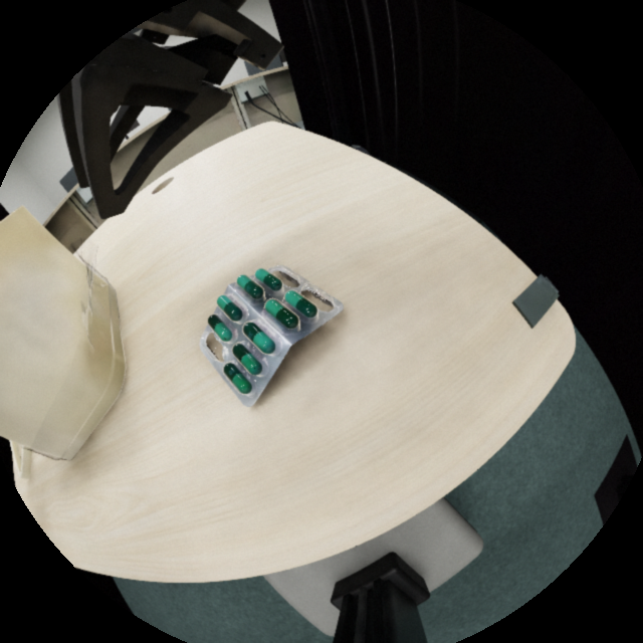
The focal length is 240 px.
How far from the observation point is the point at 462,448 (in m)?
0.09

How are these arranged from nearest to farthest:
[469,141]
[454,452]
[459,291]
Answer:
[454,452] → [459,291] → [469,141]

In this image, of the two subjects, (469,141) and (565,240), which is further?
(469,141)

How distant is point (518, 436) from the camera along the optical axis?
51.7cm

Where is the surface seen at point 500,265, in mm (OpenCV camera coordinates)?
(119, -37, 126)

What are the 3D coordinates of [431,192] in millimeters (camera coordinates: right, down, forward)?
(94, -110, 169)

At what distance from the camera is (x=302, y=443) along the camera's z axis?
0.10 meters

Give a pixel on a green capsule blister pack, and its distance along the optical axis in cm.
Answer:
(273, 318), 11.1 cm

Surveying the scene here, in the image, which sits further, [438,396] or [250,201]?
[250,201]

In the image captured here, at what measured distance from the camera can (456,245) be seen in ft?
0.46

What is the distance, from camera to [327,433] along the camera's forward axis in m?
0.10

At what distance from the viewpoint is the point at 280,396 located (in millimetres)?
114

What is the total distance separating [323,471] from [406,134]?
4.305 feet

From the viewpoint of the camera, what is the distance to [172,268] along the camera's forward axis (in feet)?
0.59

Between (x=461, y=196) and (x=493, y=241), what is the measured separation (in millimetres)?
1001

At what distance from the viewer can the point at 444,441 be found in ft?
0.29

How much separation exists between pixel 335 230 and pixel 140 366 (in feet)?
0.57

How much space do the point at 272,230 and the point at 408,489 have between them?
188mm

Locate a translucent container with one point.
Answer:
(100,339)
